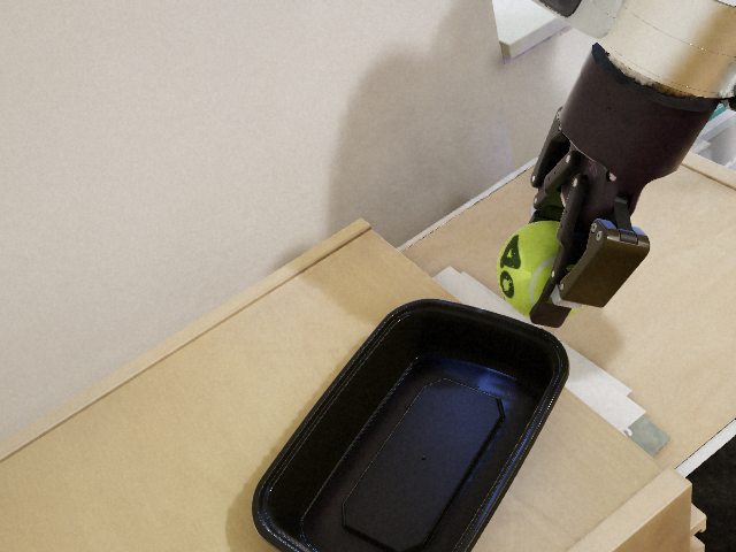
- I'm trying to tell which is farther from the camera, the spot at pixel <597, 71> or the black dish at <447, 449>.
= black dish at <447, 449>
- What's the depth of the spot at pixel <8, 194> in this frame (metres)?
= 0.670
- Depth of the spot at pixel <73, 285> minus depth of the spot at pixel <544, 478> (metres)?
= 0.217
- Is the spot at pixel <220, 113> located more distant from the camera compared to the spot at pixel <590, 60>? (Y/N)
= Y
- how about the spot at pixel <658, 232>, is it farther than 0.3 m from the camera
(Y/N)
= Y
